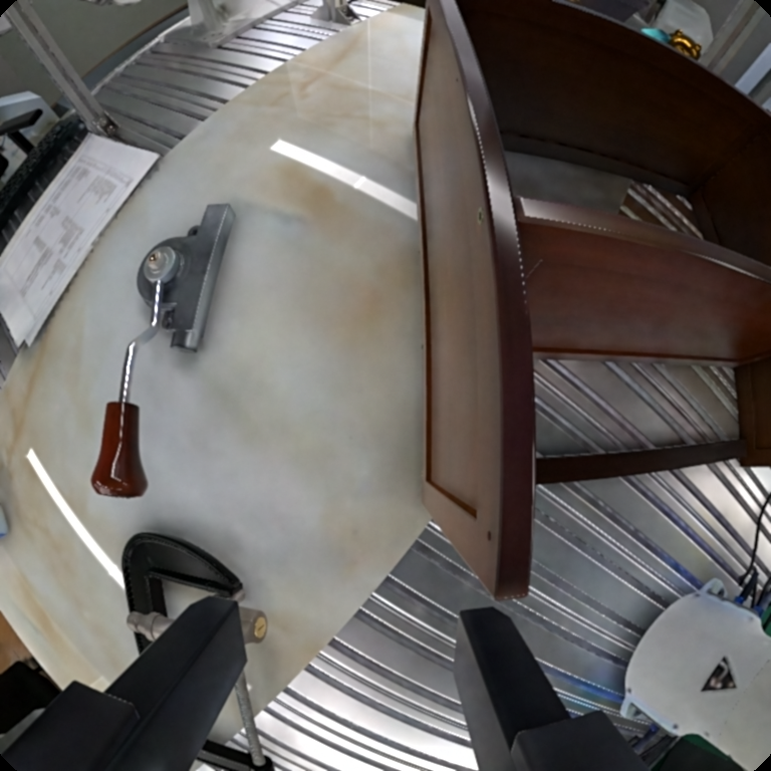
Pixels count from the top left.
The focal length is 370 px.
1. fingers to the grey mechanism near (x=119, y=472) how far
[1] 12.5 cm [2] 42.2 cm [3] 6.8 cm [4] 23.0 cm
[4] 23.0 cm
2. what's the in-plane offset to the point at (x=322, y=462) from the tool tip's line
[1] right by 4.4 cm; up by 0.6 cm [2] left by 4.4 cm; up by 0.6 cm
[2] left by 4.4 cm; up by 0.6 cm
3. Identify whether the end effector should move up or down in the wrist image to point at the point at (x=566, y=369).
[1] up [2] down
[1] up
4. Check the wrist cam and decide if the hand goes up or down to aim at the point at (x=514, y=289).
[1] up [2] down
[1] up
